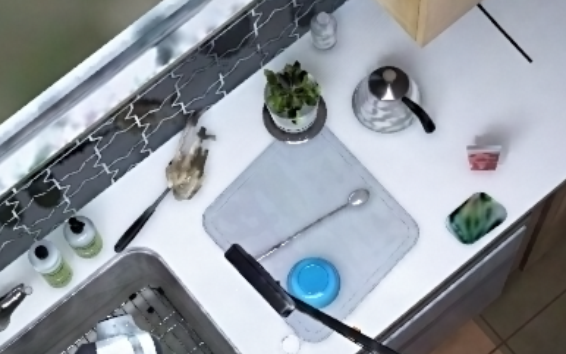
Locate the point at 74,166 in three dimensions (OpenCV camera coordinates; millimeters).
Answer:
(-437, -21, 3053)

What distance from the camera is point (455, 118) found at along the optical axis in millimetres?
3289

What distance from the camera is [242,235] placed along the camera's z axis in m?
3.224

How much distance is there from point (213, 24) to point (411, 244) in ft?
2.146

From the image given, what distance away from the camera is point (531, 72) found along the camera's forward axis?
130.49 inches

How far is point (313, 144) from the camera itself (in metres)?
3.283

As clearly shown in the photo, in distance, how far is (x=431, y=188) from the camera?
10.631ft

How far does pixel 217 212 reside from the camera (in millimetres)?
3244

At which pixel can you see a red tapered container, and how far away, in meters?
(475, 157), 3.165 meters

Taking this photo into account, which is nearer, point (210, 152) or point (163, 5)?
point (163, 5)

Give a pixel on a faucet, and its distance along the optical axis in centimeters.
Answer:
(2, 312), 313.1 centimeters

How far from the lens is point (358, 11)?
3.383m

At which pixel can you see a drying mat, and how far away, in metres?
(267, 187), 3.257 metres

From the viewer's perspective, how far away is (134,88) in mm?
2986

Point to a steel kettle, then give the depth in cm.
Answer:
[395, 91], 319.1 cm

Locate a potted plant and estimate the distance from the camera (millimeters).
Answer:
[296,115], 3183 millimeters

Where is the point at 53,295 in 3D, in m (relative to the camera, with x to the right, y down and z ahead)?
(-0.505, 0.261, 3.206)

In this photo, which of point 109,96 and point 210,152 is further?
point 210,152

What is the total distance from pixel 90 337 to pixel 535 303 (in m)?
1.340

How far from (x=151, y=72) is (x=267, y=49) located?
0.380 metres

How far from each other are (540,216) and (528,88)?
0.417 metres

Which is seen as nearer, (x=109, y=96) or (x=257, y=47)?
(x=109, y=96)

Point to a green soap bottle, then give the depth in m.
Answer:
[88, 237], 3.120 m
